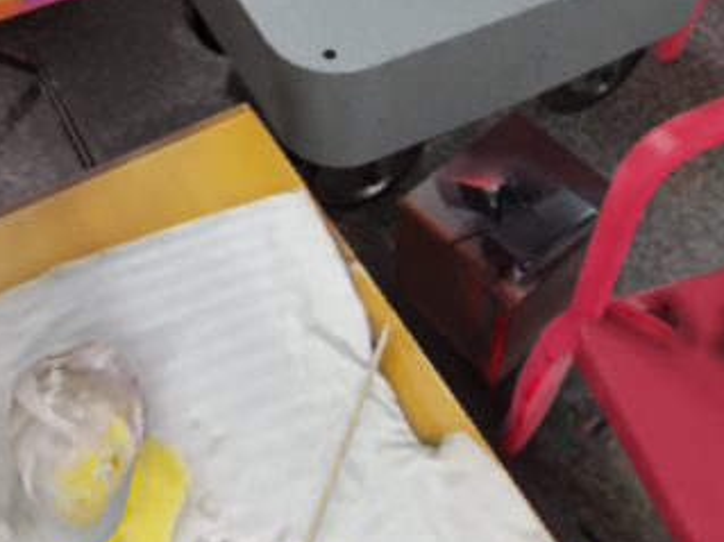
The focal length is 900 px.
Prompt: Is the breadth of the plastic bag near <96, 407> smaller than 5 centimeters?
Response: No

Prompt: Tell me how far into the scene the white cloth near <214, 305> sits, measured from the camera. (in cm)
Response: 57 centimeters

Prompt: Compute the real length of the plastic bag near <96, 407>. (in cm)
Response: 11 centimeters

